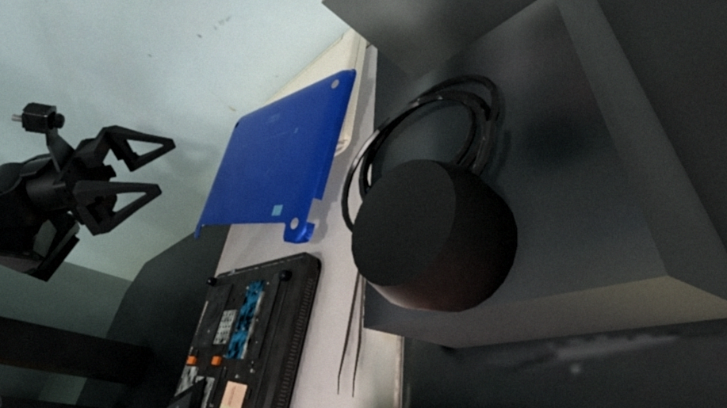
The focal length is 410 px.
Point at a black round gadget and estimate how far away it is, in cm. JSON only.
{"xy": [409, 226], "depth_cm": 15.4}
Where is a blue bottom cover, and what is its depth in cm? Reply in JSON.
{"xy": [260, 150], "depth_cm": 46.4}
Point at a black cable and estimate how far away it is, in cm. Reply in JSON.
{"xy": [486, 143], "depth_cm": 16.5}
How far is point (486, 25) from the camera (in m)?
0.230
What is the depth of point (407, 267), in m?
0.147
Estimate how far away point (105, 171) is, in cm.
55.4
